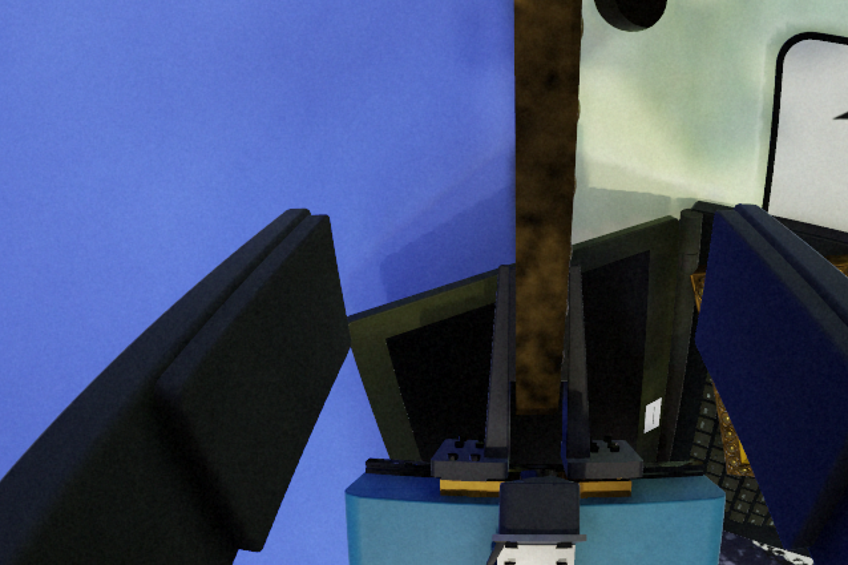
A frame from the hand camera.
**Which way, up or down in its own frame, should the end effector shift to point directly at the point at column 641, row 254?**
Shift down.

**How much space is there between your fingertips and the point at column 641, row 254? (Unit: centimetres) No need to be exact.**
It's 28cm.

